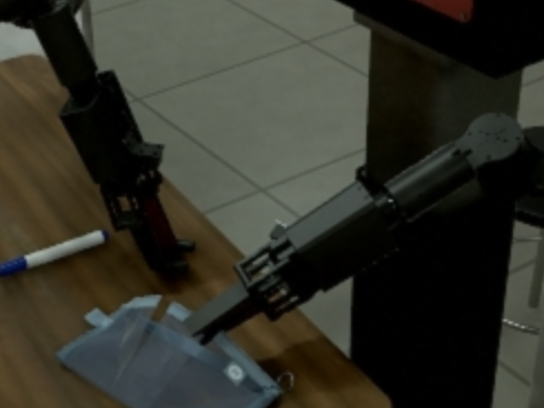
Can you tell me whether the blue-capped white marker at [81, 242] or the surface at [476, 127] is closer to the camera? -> the surface at [476, 127]
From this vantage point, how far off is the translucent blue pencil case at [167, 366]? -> 1.3 meters
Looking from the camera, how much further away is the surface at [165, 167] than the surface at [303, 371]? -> 1.8 meters
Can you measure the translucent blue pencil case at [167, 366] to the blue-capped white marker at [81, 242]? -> 0.3 meters
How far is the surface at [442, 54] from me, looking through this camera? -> 1.4 meters
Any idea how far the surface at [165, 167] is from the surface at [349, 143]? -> 0.5 meters
